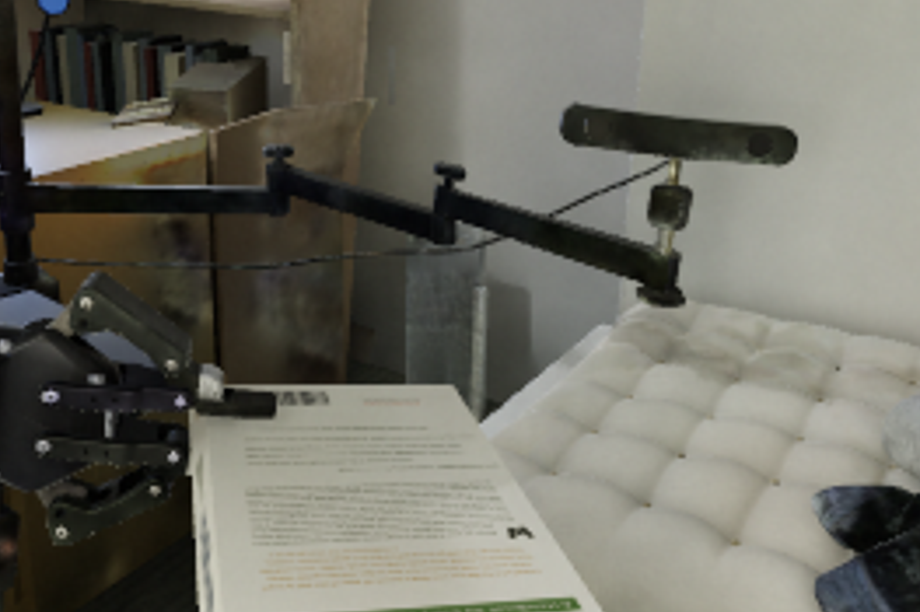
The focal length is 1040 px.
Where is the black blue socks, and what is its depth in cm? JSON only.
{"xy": [904, 585], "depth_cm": 54.6}
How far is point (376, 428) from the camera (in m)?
0.513
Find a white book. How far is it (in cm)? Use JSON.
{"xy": [330, 501], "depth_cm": 43.7}
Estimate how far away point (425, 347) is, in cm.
232.0
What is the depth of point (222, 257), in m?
1.862
